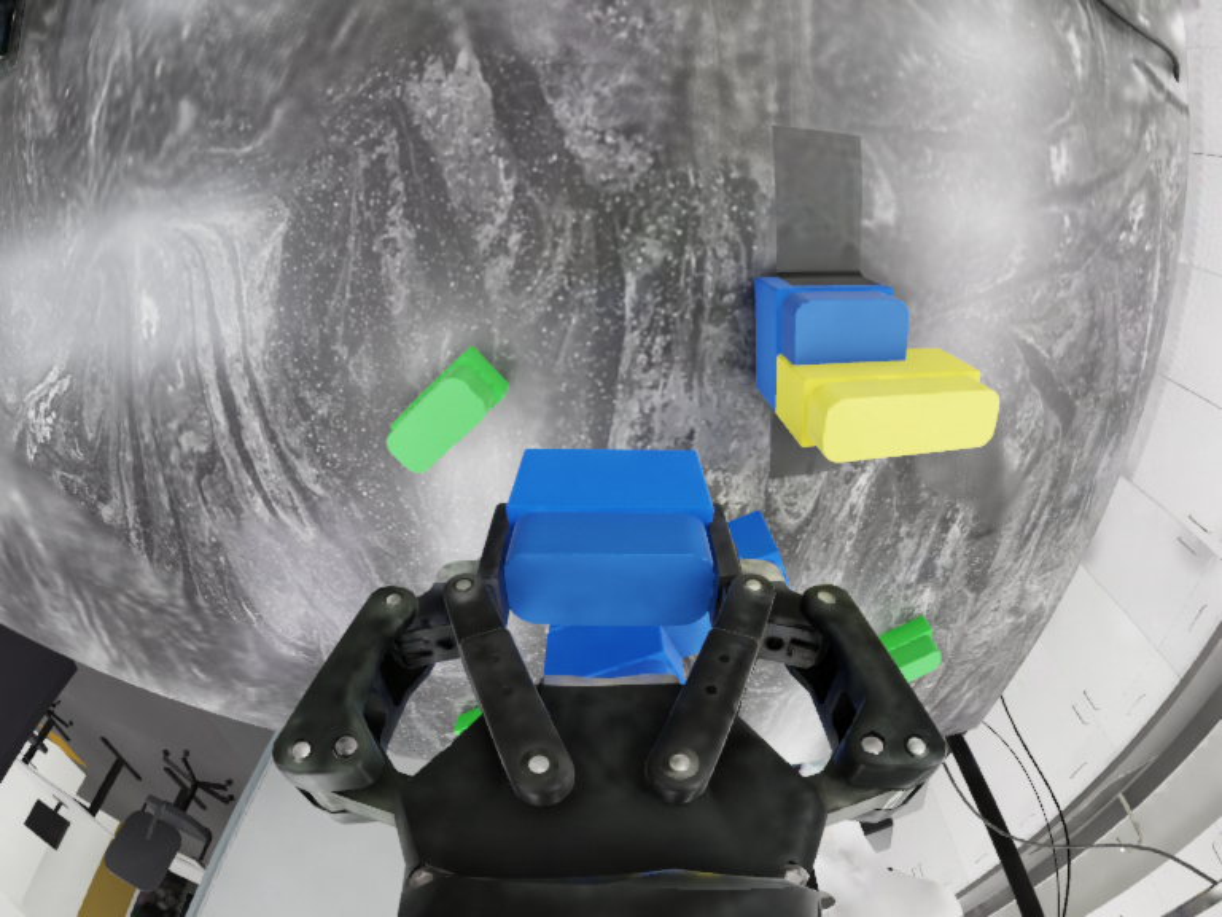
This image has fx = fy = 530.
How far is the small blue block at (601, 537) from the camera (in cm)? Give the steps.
Actual span ~ 5.6 cm
Endpoints: (512, 537), (706, 537)
Apparent span = 706 - 512 = 194 px
Depth = focal length * actual span / apparent span = 530 * 5.6 / 194 = 15.3 cm
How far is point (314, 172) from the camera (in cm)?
22.8
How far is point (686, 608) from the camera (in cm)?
15.0
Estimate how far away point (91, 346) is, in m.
0.260
